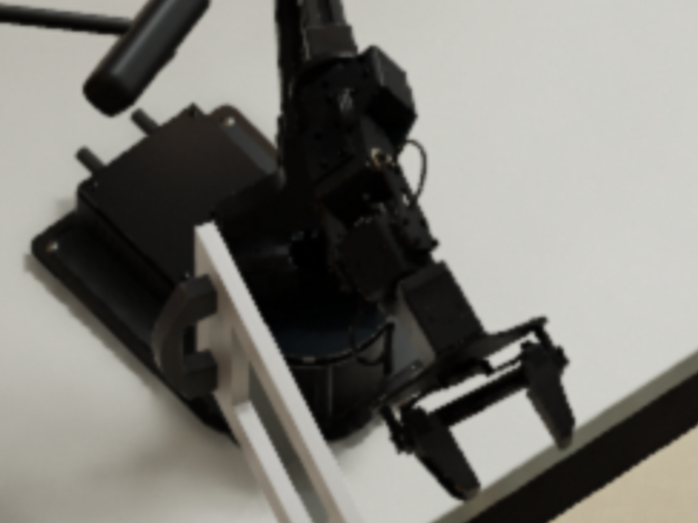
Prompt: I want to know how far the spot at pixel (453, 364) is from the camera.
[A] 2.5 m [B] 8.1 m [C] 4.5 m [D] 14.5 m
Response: [C] 4.5 m

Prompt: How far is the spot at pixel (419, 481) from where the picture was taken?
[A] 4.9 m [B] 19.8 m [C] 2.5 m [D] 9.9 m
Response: [A] 4.9 m

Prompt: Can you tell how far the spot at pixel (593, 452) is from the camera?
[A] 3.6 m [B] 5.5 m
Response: [B] 5.5 m

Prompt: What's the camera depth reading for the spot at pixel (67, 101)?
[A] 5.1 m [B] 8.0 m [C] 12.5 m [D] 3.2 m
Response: [A] 5.1 m

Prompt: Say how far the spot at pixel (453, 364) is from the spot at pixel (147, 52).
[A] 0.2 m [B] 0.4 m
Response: [A] 0.2 m

